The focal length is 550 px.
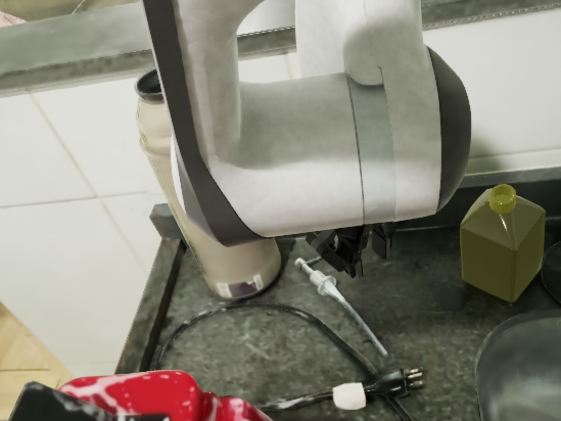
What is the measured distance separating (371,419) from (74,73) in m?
0.51

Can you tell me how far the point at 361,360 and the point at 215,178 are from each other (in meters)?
0.38

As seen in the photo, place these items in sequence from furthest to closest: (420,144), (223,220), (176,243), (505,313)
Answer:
(176,243) > (505,313) > (223,220) > (420,144)

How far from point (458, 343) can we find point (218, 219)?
392mm

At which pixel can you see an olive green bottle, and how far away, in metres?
(491, 259), 0.589 metres

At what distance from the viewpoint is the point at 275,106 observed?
31.0 cm

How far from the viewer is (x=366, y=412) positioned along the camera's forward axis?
0.57 meters

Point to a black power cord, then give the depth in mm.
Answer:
(356, 391), 570 mm

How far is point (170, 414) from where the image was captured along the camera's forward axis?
31.0cm

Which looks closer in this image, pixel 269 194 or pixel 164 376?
pixel 269 194

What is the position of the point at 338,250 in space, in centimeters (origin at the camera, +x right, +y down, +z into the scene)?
(6.0, 4.1, 56.2)

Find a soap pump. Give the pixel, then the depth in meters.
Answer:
[323,287], 0.678 meters

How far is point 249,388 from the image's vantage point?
2.043 ft

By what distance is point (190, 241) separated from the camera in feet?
2.16

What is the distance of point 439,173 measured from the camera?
30.1 cm

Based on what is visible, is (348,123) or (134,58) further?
(134,58)

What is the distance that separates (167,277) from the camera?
75.2cm

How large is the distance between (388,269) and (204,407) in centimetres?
41.5

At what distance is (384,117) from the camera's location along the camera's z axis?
0.980 feet

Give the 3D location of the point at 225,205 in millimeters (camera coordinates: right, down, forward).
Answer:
(-31, -3, 310)
